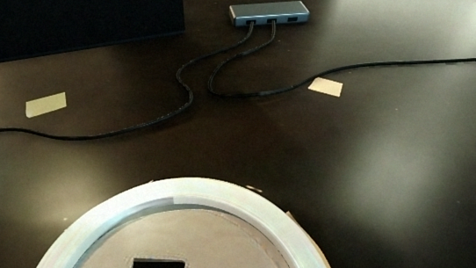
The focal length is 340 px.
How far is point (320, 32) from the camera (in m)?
0.474
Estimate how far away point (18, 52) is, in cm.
43.3
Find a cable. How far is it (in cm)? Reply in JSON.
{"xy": [310, 78], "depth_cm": 38.6}
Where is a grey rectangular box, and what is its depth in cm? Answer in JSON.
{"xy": [277, 9], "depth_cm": 49.6}
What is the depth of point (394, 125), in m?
0.329
